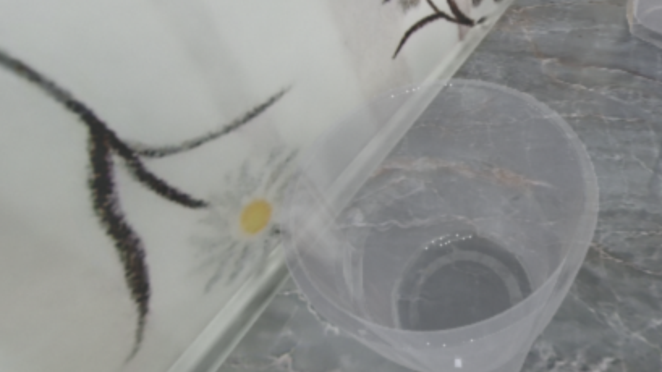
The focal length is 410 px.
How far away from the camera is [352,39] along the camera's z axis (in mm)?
251

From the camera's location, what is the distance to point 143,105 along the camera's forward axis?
18.8cm

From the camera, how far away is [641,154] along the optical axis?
18.1 centimetres

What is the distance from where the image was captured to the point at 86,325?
212 millimetres

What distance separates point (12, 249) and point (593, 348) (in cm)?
21.1

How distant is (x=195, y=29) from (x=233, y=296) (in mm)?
145

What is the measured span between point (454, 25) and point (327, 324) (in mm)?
257

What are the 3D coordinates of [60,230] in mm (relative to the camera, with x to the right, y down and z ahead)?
(-93, 13, 189)

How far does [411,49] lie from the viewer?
11.67 inches

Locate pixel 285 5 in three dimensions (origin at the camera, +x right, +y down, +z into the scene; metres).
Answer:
(-0.020, -0.092, 0.211)

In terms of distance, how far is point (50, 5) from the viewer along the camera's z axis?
0.16 metres

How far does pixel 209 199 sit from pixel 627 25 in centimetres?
28.5

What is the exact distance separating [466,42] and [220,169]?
0.744ft

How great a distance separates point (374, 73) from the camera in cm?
27.7

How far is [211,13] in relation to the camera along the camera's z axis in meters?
0.19

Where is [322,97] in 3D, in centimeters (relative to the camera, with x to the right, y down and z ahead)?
(-0.1, -5.5, 25.3)

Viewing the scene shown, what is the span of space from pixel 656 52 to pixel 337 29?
0.20 m

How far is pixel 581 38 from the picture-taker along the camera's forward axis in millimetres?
244
